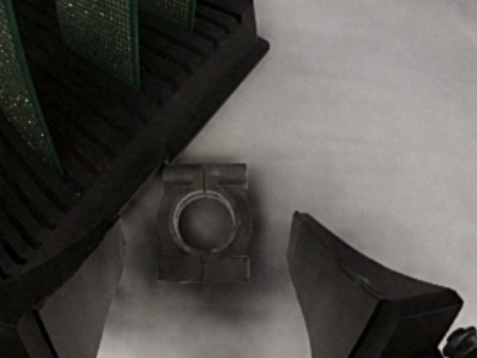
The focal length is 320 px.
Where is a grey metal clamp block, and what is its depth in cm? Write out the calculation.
Pixel: (226, 181)
Endpoints: (204, 170), (204, 282)
Size in pixels = 282 − 170 = 112 px
Real size ≈ 4.7 cm
Depth = focal length × real size / size in pixels = 320 × 4.7 / 112 = 13.4 cm
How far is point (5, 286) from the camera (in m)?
0.06
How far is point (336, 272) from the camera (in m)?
0.07
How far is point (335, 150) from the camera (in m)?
0.15
